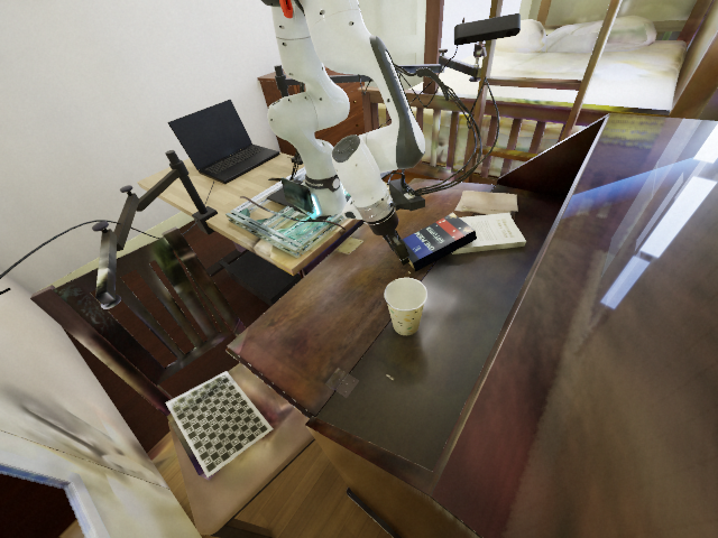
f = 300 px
depth of the coffee cup at (404,316)
(in cm) Roughly is fine. Answer: Looks like 60 cm.
depth of pixel (497,260)
(in cm) Roughly is fine. Answer: Looks like 80 cm.
depth of the laptop at (217,135)
(in cm) Roughly is fine. Answer: Looks like 158 cm.
depth of the beige folded paper at (468,201)
(in cm) Roughly is fine. Answer: Looks like 100 cm.
